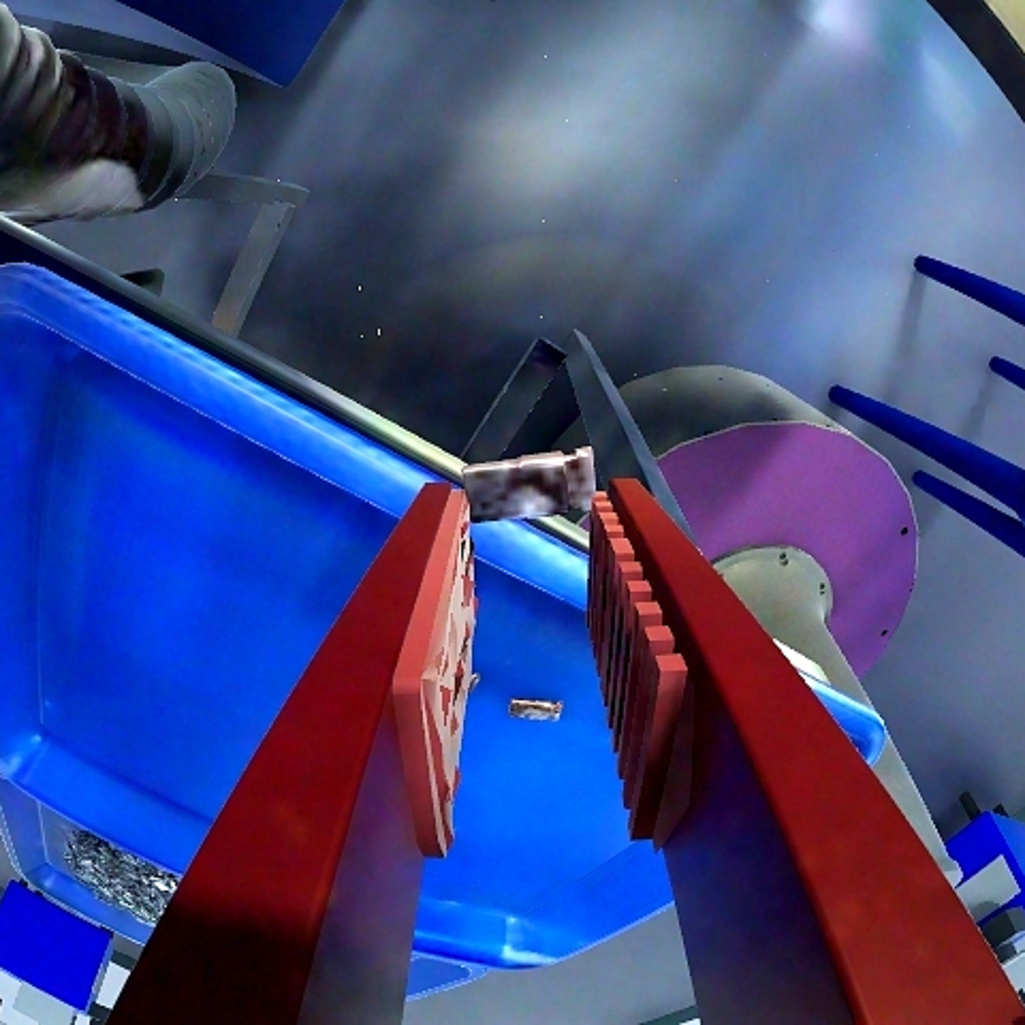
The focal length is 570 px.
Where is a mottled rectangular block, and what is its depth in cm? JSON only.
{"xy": [537, 490], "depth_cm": 7.3}
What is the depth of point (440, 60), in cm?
62.2
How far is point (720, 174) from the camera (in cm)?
69.3
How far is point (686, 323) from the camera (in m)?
0.805
